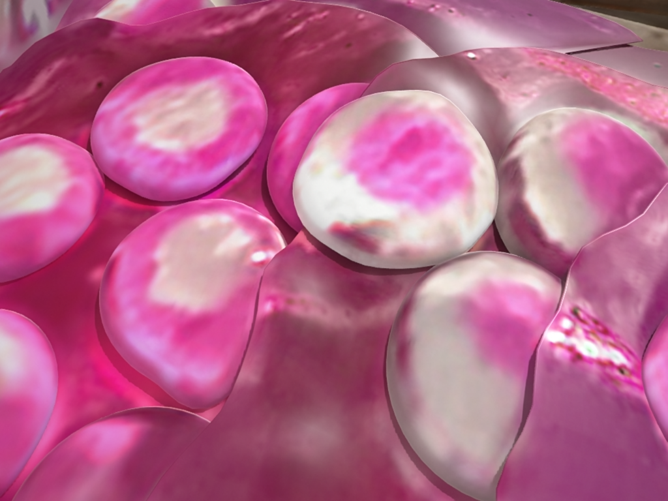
**Question:** Looking at this photo, would you say pixel column 425, row 416 is nearer to the camera than the cracker at column 432, row 163?
**Answer:** Yes

**Question:** From this vantage point, how far off is pixel column 57, row 474? Give it in m.
**Answer:** 0.150 m

**Question:** What is the true 3D distance from pixel column 425, row 416 to the cracker at column 432, row 163? Give it in m.
**Answer:** 0.099 m

**Question:** How much further from the camera does pixel column 478, row 169 appear to be than pixel column 106, row 453? Give it in m.
**Answer:** 0.045 m

**Question:** Find the depth of pixel column 573, row 214. Give it in m.
**Answer:** 0.191 m

